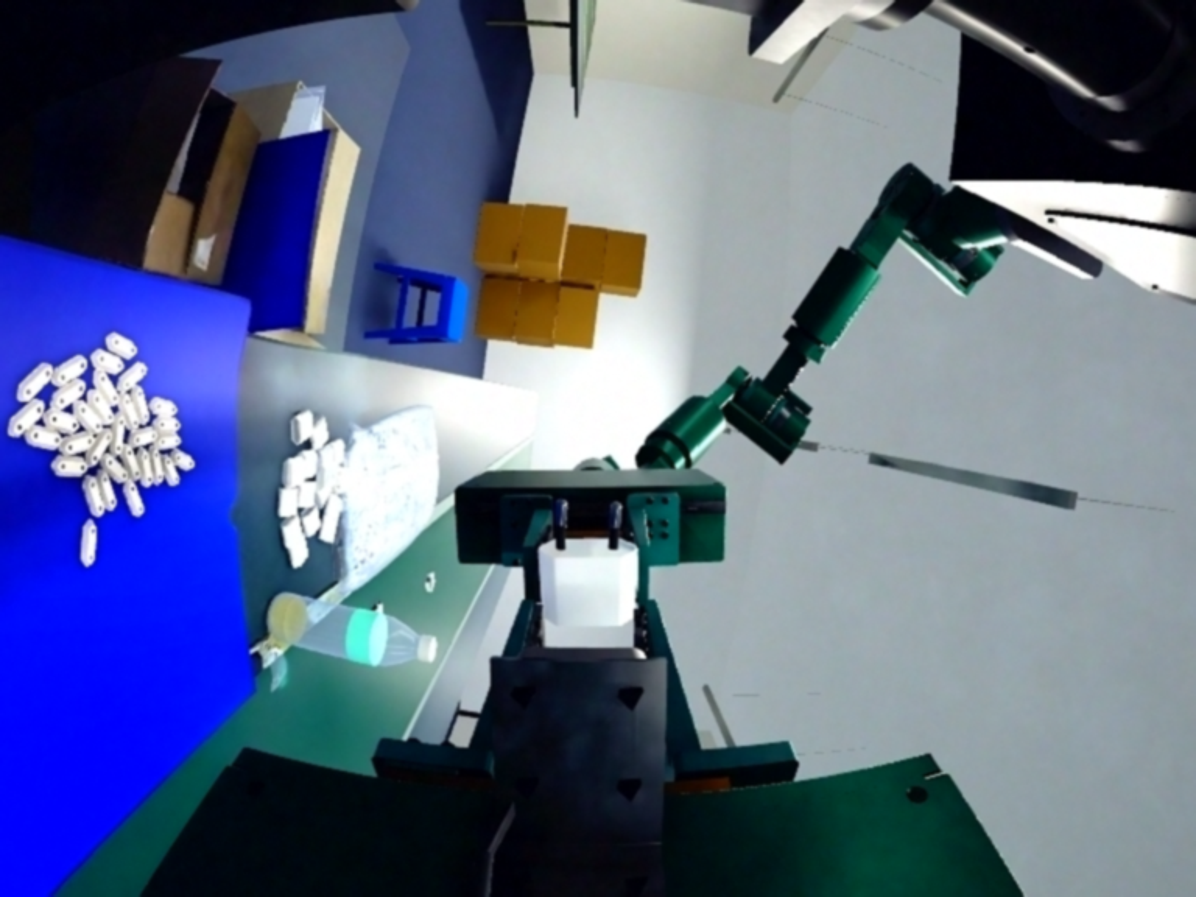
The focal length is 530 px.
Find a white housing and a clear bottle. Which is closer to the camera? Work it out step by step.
White housing: pixel (569, 592), depth ~ 18.4 cm
Clear bottle: pixel (348, 631), depth ~ 50.5 cm
Compare the depths: 18.4 < 50.5
Answer: white housing
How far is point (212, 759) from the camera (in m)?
0.365
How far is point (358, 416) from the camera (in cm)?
74.8
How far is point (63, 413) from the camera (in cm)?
20.8
